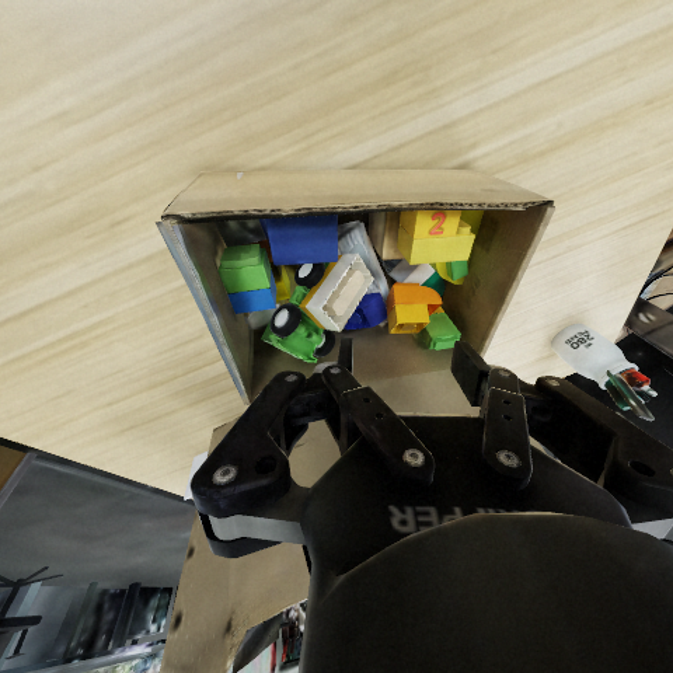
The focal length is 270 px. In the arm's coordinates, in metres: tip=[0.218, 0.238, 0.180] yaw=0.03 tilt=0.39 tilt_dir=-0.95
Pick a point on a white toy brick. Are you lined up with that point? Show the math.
White toy brick: at (351, 279)
Where the gripper would land: (364, 270)
Gap right in the image: about -0.016 m
Gap up in the image: about 0.001 m
Image right, in the arm's axes = (cos(yaw), sin(yaw)) = (cos(0.03), sin(0.03)) = (1.000, 0.030)
Image up, in the arm's axes = (-sin(yaw), cos(yaw)) = (-0.030, 1.000)
Move = gap right * image right + gap up * image up = -0.016 * (1.000, 0.030) + 0.001 * (-0.030, 1.000) = (-0.016, 0.001) m
Goal = tip + move = (0.218, 0.238) + (-0.016, 0.001) = (0.202, 0.239) m
Distance to move = sqrt((-0.016)^2 + 0.001^2) = 0.016 m
Lined up (within 0.02 m)? 0.016 < 0.02, so yes
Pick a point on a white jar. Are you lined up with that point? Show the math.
White jar: at (571, 347)
Where the gripper would land: (364, 270)
Gap right in the image: about 0.346 m
Gap up in the image: about -0.164 m
Image right, in the arm's axes = (cos(yaw), sin(yaw)) = (cos(0.03), sin(0.03)) = (1.000, 0.030)
Image up, in the arm's axes = (-sin(yaw), cos(yaw)) = (-0.030, 1.000)
Move = gap right * image right + gap up * image up = 0.346 * (1.000, 0.030) + (-0.164) * (-0.030, 1.000) = (0.351, -0.154) m
Goal = tip + move = (0.218, 0.238) + (0.351, -0.154) = (0.569, 0.084) m
Distance to move = sqrt(0.351^2 + (-0.154)^2) = 0.383 m
Lined up (within 0.02 m)? 0.383 >= 0.02, so no
